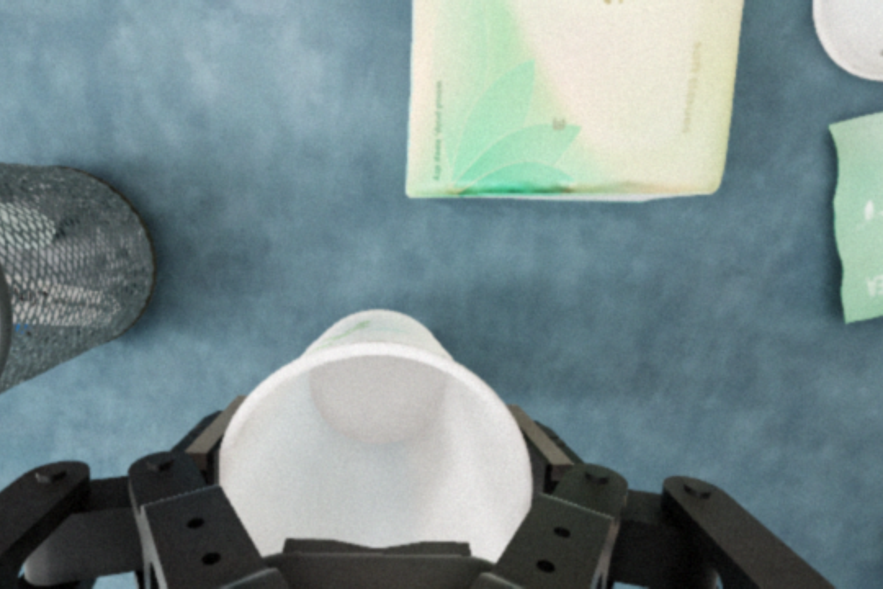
Tell me the horizontal and vertical moves to align the end effector with the black mesh pen holder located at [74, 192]. Use a full sentence.
=> Along its own axes, the gripper should go toward the black mesh pen holder by 11.7 centimeters left and 7.1 centimeters up.
distance camera the black mesh pen holder
Use a full sentence.
=> In camera coordinates, the black mesh pen holder has a depth of 18.9 centimeters.
